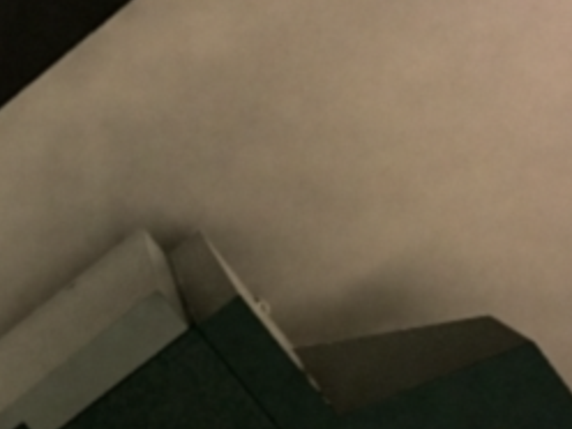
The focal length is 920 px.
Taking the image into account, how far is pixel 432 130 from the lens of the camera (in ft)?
0.85

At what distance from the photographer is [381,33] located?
252mm

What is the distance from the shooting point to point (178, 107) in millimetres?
244

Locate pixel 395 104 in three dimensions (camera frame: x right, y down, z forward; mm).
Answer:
(28, -29, 255)

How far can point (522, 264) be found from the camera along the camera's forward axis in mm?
269

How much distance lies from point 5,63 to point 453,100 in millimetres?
163

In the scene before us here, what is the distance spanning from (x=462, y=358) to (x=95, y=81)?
0.12 metres

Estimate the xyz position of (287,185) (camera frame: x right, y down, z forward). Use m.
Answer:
(0.000, -0.008, 0.253)

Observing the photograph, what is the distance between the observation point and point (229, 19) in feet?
0.80

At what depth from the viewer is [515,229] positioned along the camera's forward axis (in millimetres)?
267

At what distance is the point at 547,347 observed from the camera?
0.898ft

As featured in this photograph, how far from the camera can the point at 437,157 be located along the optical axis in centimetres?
26.0

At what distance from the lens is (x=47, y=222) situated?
24.2 centimetres

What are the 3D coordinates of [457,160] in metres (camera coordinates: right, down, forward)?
(0.045, -0.014, 0.261)

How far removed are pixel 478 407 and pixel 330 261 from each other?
0.269 ft
